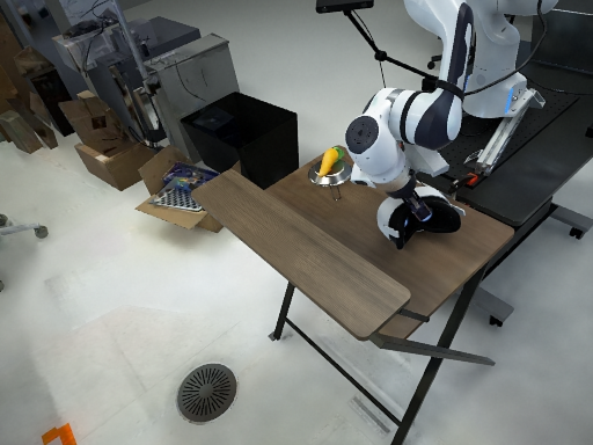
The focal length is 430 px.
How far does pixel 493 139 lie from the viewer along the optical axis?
123.8cm

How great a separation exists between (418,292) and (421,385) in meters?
0.44

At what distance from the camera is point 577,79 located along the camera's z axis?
1.52 meters

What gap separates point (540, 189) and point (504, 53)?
1.255 feet

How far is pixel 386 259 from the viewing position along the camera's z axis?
3.423ft

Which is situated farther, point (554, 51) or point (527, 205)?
point (554, 51)

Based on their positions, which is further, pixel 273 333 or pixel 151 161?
pixel 151 161

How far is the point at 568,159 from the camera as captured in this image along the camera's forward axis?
1.21m

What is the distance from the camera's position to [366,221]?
3.766 feet

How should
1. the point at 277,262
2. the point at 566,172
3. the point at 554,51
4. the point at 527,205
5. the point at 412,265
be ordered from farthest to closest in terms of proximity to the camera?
the point at 554,51 > the point at 566,172 > the point at 527,205 > the point at 412,265 > the point at 277,262

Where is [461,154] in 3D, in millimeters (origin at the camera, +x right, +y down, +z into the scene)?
(489, -201, 1274)

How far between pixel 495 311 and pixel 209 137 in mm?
1635

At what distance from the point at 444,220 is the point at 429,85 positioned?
2.490ft

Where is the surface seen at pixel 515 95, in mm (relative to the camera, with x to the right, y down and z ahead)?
(660, -381, 1294)

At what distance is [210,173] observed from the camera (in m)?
2.35

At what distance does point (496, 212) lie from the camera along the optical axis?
109.8 centimetres

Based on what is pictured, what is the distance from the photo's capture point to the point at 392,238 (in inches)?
40.16

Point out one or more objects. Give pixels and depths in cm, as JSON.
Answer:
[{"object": "yellow-orange carrot", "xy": [332, 157], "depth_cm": 129.4}, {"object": "silver metal pan", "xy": [337, 176], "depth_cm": 128.2}]
